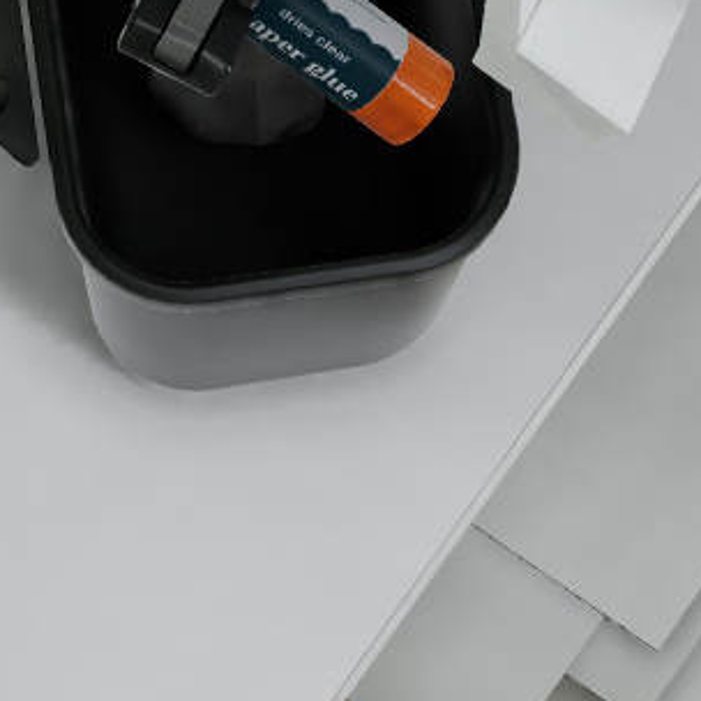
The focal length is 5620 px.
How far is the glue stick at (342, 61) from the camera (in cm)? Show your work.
Physical size ≈ 2.7 cm
Edge pixels: (321, 91), (381, 11)
Size in the image = √((381 - 321)² + (91 - 11)²) = 100 px
Distance from the camera = focal length · physical size / size in the image = 5620 · 2.7 / 100 = 151.7 cm
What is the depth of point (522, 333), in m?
1.696
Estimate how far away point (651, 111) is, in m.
1.715
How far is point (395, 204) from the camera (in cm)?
170.2
